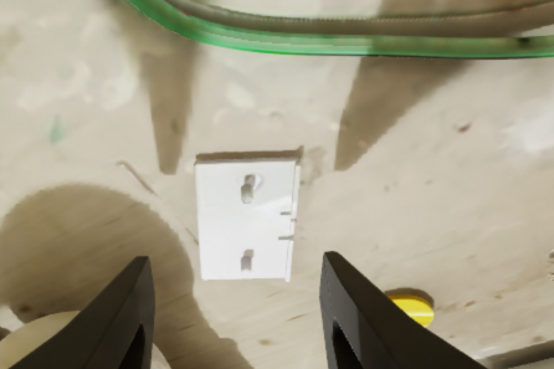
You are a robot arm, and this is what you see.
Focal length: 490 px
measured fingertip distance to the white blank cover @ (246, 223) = 2cm
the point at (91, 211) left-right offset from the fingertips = Left: 4cm
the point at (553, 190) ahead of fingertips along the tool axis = 2cm
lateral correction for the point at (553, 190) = Right: 8cm
